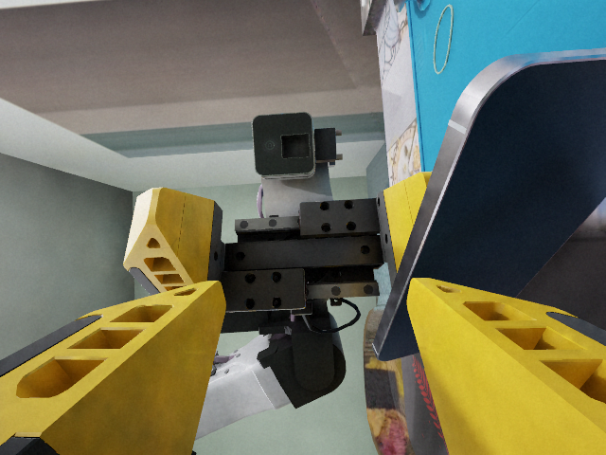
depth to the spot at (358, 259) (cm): 17
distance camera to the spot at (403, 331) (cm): 14
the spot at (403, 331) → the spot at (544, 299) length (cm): 9
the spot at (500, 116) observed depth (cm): 6
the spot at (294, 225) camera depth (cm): 18
